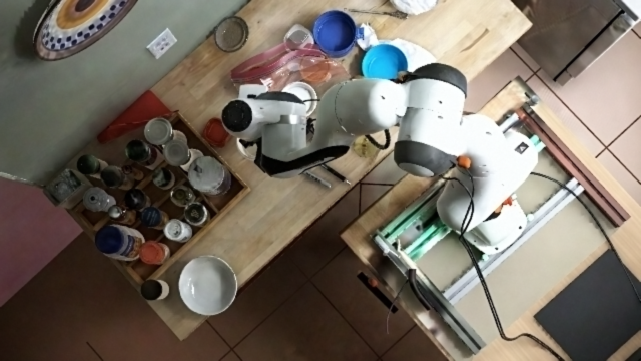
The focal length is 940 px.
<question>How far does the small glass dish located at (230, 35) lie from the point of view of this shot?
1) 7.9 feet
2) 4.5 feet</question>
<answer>1) 7.9 feet</answer>
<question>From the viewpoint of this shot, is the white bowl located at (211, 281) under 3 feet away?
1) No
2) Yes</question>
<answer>1) No</answer>
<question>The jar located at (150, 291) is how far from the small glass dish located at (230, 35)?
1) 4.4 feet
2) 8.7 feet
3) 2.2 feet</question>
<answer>3) 2.2 feet</answer>
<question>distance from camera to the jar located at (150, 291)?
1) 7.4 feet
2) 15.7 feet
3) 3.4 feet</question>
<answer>1) 7.4 feet</answer>
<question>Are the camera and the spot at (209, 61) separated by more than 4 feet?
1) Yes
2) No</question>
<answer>1) Yes</answer>
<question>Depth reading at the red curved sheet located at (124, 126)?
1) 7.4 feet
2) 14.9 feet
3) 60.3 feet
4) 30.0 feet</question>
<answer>1) 7.4 feet</answer>
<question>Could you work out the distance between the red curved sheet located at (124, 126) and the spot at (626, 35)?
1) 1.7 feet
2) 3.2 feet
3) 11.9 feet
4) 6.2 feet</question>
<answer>4) 6.2 feet</answer>
